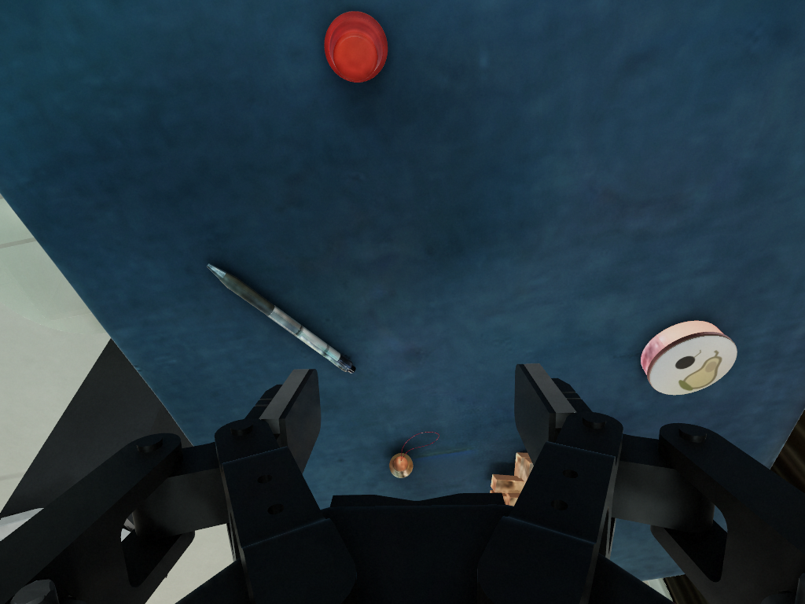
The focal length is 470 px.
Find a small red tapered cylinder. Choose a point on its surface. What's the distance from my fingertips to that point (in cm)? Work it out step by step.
Where the fingertips would meet: pixel (416, 395), depth ≈ 15.2 cm
Small red tapered cylinder: pixel (360, 57), depth ≈ 23.1 cm
Forward = object depth − fingertip depth = 23.1 − 15.2 = 7.9 cm
Right of the fingertips ≈ -2.5 cm
Down from the fingertips ≈ -15.0 cm
Straight-line distance = √(forward² + right² + down²) = √(7.9² + (-2.5)² + (-15.0)²) = 17.1 cm
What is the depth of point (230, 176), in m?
0.291
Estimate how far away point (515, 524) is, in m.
0.064
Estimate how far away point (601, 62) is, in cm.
26.4
